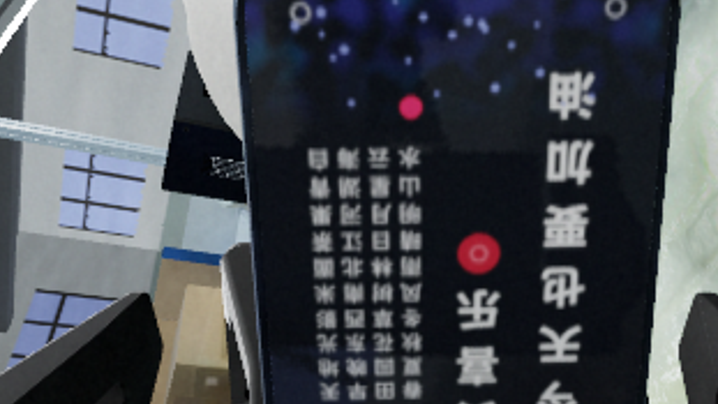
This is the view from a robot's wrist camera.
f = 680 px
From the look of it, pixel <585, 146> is 11.6 centimeters from the camera.
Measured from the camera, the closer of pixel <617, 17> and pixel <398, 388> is pixel <617, 17>.
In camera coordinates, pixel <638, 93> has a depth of 11.3 centimeters.
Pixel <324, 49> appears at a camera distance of 11.4 centimeters.
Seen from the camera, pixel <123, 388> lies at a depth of 10.9 centimeters.
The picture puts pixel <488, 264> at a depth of 12.4 centimeters.
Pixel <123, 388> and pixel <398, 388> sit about 5.0 centimeters from each other.
